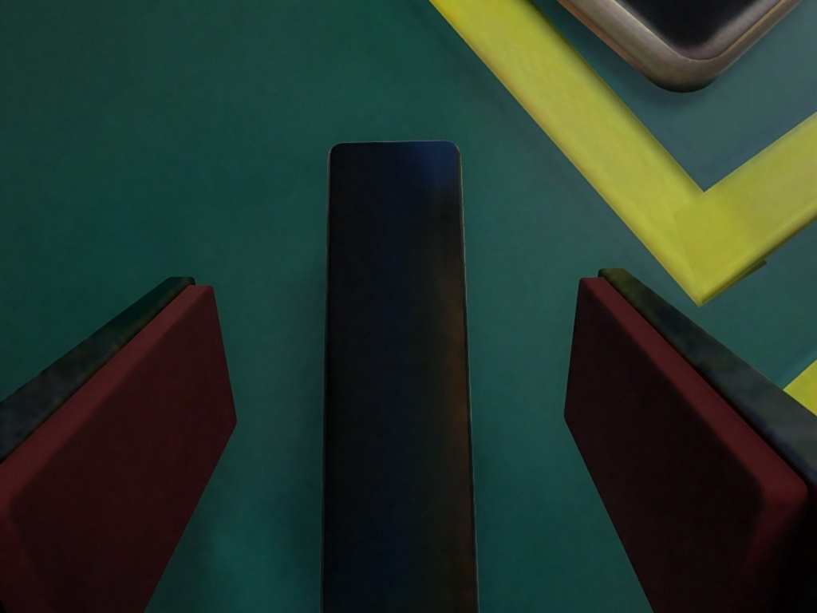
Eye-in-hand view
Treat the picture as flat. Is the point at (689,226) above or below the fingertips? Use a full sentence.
In the picture, the point at (689,226) is above the fingertips.
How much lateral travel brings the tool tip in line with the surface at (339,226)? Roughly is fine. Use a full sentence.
To line the gripper up with the surface at (339,226), it needs to move 1 cm to the left.
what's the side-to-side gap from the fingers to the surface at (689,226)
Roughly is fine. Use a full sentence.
Measured left/right from the fingertips, the surface at (689,226) sits 7 cm to the right.
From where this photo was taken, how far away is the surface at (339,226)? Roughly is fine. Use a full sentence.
Measured from the camera, the surface at (339,226) is 9 cm away.
